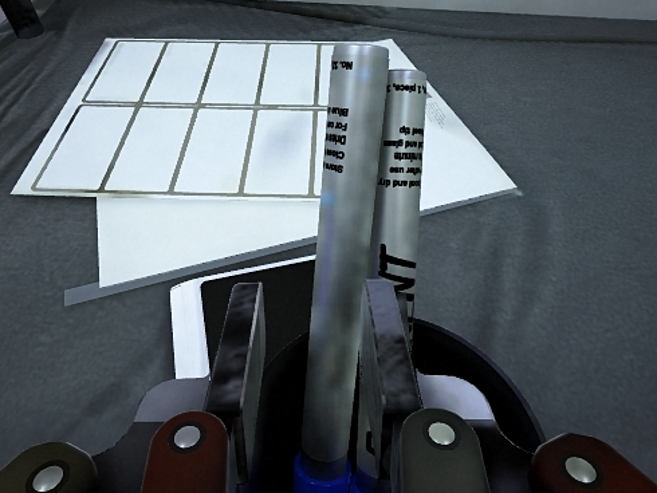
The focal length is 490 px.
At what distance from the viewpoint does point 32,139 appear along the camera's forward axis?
38.3 cm

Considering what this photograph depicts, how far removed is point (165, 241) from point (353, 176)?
228 millimetres

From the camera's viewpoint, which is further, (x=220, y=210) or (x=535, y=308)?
(x=220, y=210)

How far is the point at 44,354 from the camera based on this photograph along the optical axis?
27.4cm

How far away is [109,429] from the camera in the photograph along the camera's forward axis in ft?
0.81

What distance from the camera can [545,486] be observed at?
0.230 feet

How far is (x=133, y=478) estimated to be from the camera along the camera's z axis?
0.245 ft

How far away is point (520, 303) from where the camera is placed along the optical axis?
300 mm

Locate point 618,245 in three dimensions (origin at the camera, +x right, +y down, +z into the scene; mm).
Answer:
(191, -1, 331)

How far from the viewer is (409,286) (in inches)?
5.44

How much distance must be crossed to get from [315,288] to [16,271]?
259mm

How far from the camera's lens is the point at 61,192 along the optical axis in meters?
0.34

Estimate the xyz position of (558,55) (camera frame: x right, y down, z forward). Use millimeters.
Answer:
(222, -185, 474)

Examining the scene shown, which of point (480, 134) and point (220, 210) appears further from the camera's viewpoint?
point (480, 134)

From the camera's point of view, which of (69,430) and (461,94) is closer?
(69,430)

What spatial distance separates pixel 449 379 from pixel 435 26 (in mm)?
483

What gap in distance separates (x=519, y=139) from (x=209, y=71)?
10.88 inches
